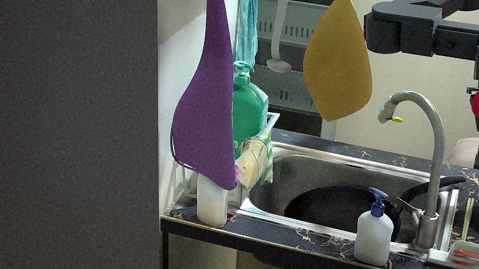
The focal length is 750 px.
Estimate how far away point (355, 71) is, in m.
1.473
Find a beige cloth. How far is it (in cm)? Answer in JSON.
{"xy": [256, 169], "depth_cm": 176.6}
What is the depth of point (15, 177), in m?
1.856
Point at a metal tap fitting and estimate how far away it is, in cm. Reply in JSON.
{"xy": [412, 210], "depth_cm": 173.8}
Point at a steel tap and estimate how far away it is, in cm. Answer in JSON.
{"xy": [425, 227], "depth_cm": 166.4}
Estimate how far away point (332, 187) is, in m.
2.052
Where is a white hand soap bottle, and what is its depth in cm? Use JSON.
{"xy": [373, 250], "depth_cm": 161.9}
